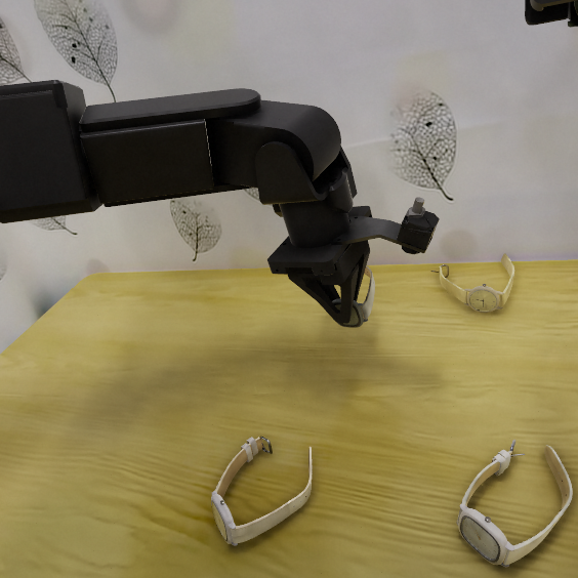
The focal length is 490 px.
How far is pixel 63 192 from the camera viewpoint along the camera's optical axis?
383 mm

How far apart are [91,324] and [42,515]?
0.312 m

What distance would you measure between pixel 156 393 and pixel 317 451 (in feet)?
0.677

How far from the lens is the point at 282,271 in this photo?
0.434 meters

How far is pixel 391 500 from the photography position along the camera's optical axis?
1.254ft

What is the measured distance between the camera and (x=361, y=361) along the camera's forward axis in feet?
1.697

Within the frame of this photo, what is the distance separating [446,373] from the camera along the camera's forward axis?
479 mm

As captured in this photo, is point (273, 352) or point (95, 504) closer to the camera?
point (95, 504)

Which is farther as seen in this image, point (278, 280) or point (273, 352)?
point (278, 280)

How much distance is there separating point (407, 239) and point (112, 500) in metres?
0.344

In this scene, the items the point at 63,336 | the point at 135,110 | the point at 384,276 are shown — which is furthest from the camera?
the point at 63,336

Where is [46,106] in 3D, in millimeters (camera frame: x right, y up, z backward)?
(-185, 139, -361)

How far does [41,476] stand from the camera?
1.561 feet

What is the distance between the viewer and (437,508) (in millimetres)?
370

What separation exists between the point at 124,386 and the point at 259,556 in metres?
0.275

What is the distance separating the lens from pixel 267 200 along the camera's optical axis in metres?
0.413

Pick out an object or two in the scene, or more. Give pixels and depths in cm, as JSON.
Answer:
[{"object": "beige watch", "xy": [486, 296], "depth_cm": 52.7}, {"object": "grey watch", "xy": [358, 316], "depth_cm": 49.0}, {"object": "white watch", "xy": [498, 544], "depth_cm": 31.7}]

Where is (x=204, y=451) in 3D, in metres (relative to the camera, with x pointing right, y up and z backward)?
(-0.080, -0.152, -0.460)
